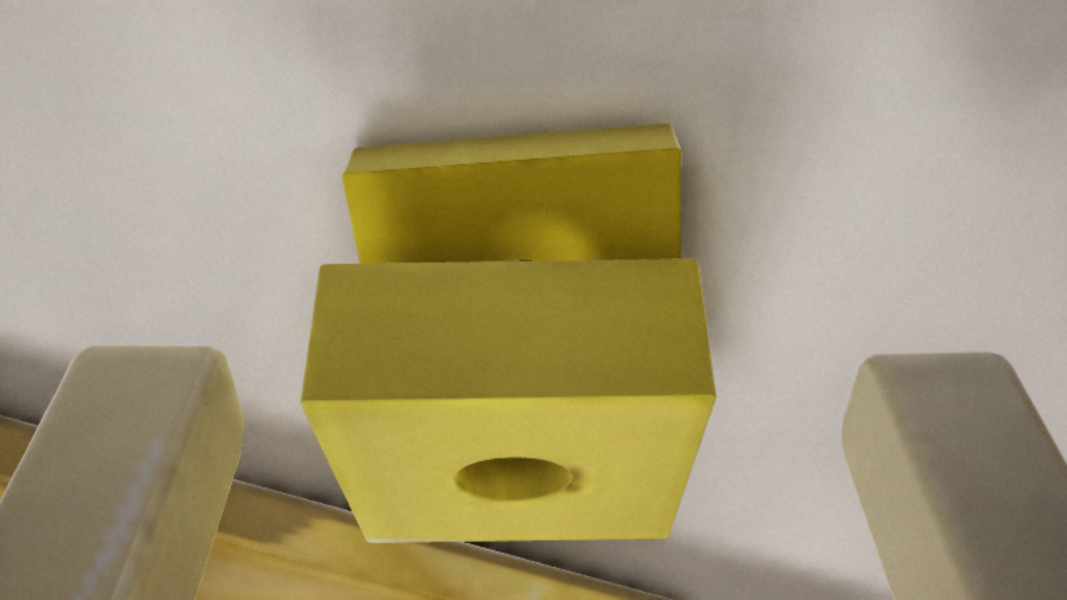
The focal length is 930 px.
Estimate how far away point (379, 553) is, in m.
0.175
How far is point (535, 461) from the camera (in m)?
0.141
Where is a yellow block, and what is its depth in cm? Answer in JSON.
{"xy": [475, 440], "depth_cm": 11.9}
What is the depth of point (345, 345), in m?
0.114
